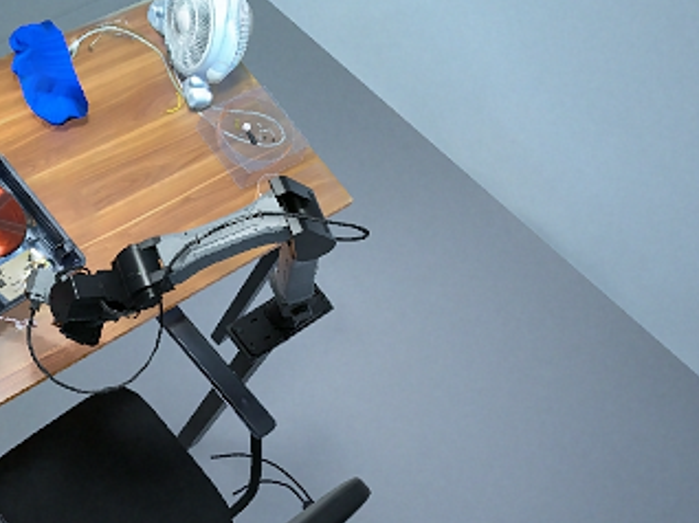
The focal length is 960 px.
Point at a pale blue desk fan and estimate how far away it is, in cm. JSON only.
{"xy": [203, 23], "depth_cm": 183.1}
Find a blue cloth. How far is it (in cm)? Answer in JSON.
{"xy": [42, 47], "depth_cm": 184.2}
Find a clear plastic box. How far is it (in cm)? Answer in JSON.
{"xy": [218, 117], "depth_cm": 187.1}
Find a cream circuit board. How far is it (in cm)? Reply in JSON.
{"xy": [18, 275], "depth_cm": 163.6}
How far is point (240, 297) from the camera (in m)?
2.323
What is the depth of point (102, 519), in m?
1.803
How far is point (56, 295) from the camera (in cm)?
135.4
